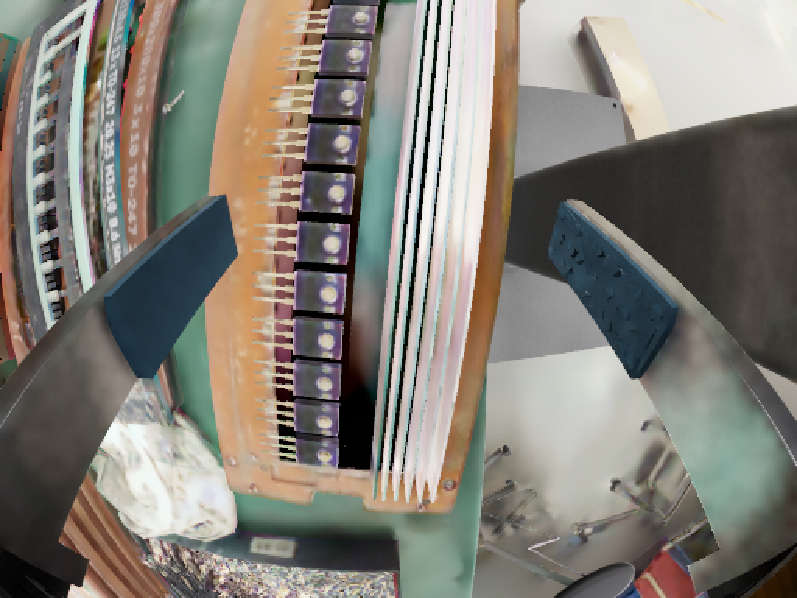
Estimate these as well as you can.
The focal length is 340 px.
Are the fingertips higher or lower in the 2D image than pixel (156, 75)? Lower.
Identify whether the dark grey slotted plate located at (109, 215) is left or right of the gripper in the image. left
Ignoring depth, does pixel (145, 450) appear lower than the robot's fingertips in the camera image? Yes.
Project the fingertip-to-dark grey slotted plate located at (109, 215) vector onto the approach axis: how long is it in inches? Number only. 2.2
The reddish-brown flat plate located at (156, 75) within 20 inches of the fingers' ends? Yes.
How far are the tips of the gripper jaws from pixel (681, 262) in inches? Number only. 7.9
